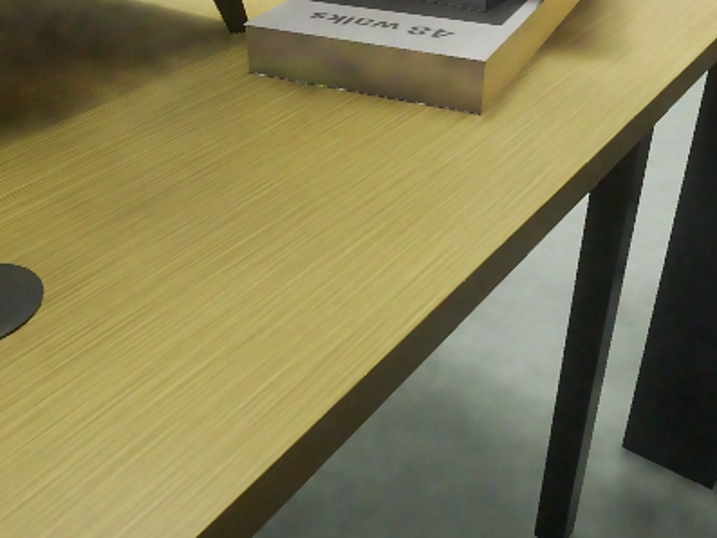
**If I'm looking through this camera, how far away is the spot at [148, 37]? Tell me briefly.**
The camera is 0.623m from the spot at [148, 37].

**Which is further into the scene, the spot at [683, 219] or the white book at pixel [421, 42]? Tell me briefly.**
The spot at [683, 219] sits farther back.

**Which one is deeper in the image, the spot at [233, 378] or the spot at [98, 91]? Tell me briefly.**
The spot at [98, 91] is farther.

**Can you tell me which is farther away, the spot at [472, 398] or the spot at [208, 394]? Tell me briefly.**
The spot at [472, 398] sits farther back.

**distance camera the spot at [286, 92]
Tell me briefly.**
Estimated at 0.527m.

